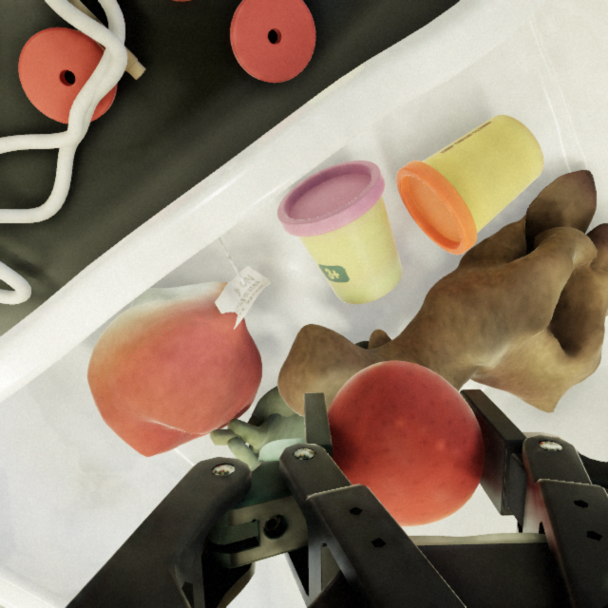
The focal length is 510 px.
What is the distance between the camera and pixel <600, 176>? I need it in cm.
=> That's 28.3 centimeters.
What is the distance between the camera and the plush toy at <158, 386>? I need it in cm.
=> That's 20.9 centimeters.
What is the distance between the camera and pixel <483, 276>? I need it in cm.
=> That's 25.5 centimeters.
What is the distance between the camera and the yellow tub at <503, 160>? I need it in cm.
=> That's 23.3 centimeters.
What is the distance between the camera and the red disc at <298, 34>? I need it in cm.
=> That's 22.2 centimeters.
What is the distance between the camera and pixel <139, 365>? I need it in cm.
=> That's 21.1 centimeters.
